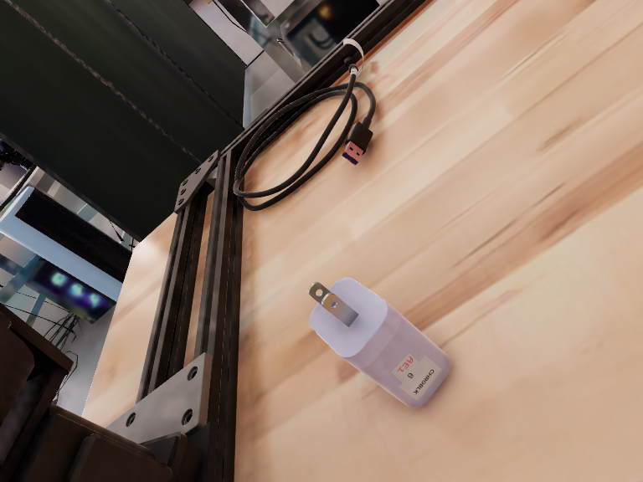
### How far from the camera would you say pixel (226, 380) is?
~31.0 centimeters

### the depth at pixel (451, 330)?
~22.5 centimeters

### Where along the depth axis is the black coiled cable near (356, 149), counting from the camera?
~36.5 centimeters

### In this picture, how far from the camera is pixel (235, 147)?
~53.6 centimeters

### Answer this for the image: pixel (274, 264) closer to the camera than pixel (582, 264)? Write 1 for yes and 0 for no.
0

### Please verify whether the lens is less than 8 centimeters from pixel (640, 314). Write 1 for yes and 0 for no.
0

